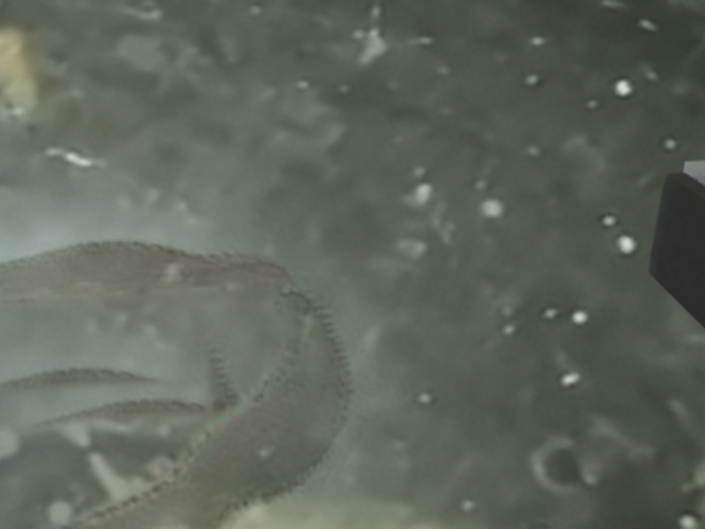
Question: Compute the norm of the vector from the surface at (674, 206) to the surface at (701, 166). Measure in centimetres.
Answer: 0.6 cm

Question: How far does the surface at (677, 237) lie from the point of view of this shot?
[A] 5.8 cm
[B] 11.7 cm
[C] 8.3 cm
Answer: C

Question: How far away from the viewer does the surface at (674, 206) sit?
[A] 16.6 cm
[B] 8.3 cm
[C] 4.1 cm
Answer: B

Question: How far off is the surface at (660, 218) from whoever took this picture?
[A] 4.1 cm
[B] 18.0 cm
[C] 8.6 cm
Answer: C

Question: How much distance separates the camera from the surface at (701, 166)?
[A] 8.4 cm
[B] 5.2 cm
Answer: A

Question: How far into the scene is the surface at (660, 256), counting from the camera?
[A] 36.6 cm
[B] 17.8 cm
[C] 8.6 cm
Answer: C

